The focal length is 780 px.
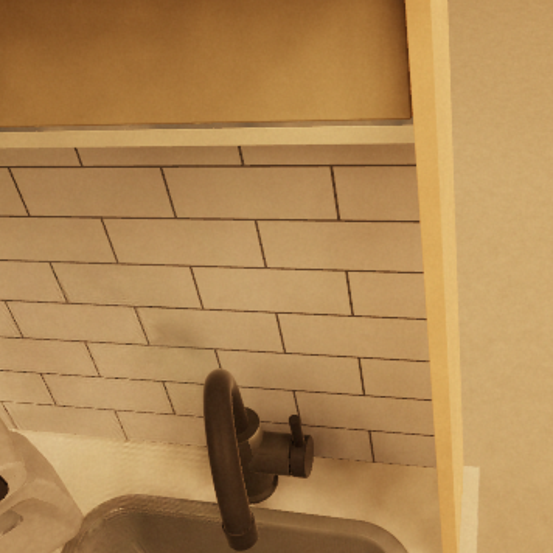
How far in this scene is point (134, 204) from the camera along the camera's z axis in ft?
1.528

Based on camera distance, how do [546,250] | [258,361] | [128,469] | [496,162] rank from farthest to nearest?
[496,162] → [546,250] → [128,469] → [258,361]

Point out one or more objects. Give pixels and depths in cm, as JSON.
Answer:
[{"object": "tap lever", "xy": [306, 441], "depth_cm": 54.1}]

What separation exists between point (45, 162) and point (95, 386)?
0.203 metres

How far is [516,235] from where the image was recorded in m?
1.779

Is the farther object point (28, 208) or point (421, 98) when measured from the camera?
point (28, 208)

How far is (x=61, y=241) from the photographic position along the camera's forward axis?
1.647 ft

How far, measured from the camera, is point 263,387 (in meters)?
0.554

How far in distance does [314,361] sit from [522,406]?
1013 millimetres

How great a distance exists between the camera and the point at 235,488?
1.430ft

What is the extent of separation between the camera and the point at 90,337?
0.561m

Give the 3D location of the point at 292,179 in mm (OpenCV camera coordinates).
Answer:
(9, -53, 426)

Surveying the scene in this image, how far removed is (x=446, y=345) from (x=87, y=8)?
22.2 centimetres

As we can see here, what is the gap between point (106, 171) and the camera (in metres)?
0.454

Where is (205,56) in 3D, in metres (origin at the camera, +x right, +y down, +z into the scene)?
(-0.029, -0.090, 0.316)

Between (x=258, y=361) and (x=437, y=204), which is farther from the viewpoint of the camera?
(x=258, y=361)

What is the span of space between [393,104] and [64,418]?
431 mm

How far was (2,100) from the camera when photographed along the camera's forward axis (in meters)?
0.356
